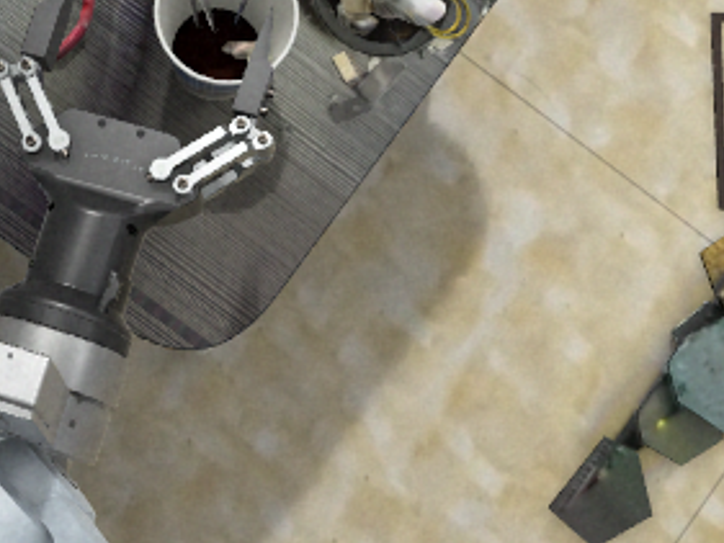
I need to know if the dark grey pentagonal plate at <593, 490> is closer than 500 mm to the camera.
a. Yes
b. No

b.

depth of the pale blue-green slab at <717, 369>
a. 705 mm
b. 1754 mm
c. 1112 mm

c.

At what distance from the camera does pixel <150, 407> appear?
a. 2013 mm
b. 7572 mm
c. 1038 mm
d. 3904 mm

c.

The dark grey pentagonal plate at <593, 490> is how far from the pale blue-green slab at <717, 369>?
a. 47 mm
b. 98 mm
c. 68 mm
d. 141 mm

d.

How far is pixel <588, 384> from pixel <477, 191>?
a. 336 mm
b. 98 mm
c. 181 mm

c.

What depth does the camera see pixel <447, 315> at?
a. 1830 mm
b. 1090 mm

b.

